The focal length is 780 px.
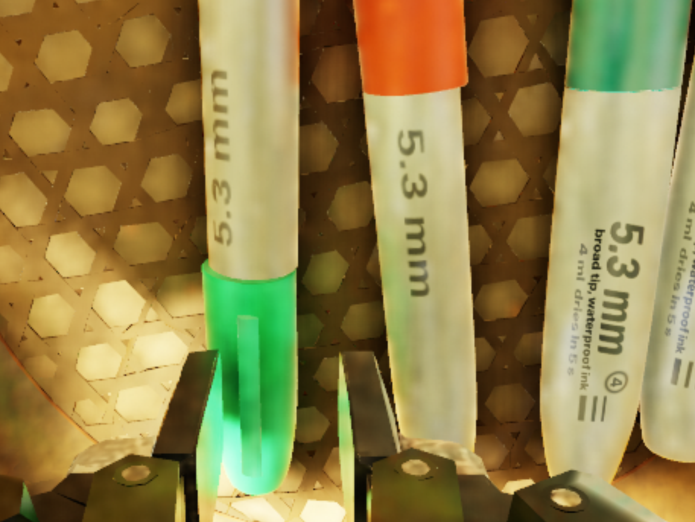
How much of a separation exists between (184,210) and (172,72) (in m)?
0.03

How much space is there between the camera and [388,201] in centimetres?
14.4

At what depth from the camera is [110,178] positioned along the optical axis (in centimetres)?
15.3

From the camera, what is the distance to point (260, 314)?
0.15 meters

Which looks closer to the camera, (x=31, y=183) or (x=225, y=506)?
(x=31, y=183)

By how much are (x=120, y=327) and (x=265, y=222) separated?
0.05m

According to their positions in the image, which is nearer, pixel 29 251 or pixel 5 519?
pixel 5 519

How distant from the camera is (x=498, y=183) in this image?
0.518ft

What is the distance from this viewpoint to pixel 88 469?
0.11 m

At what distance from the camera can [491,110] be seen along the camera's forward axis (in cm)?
15.2

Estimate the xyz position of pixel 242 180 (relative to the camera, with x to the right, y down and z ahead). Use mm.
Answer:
(-19, -14, 137)

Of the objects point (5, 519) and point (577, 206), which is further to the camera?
point (577, 206)

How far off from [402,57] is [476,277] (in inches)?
2.08

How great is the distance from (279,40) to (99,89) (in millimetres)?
39

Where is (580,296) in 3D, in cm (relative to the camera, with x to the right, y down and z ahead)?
(4.4, 0.7, 15.2)

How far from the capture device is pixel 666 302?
6.14 inches

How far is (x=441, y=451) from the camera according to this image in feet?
0.39
